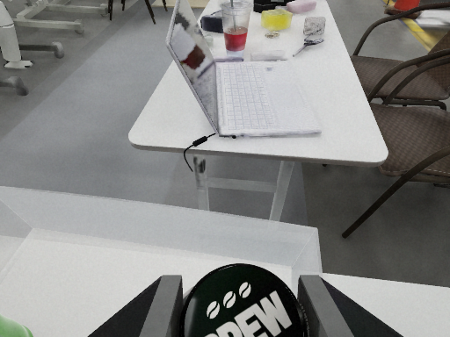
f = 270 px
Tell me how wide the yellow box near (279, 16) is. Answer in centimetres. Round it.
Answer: 9 centimetres
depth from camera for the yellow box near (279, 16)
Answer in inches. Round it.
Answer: 42 inches
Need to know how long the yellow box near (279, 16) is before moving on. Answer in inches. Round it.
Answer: 5 inches
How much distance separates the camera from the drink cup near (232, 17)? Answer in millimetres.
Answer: 822 millimetres
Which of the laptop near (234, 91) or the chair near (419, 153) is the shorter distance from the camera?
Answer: the laptop
